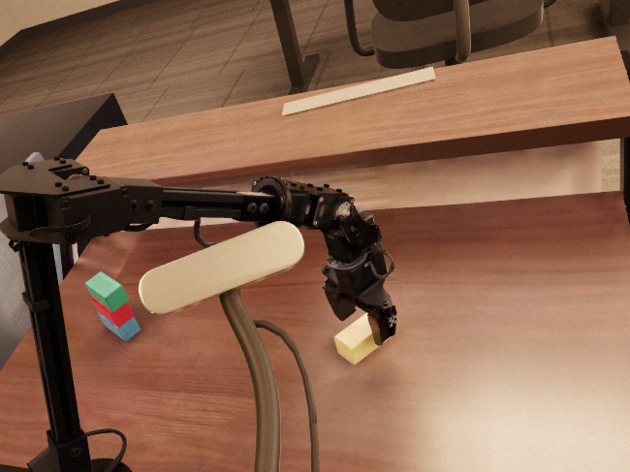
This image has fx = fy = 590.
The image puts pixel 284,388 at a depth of 26.4in.
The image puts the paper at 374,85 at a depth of 36.2in.
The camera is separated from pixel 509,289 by 28.5in.
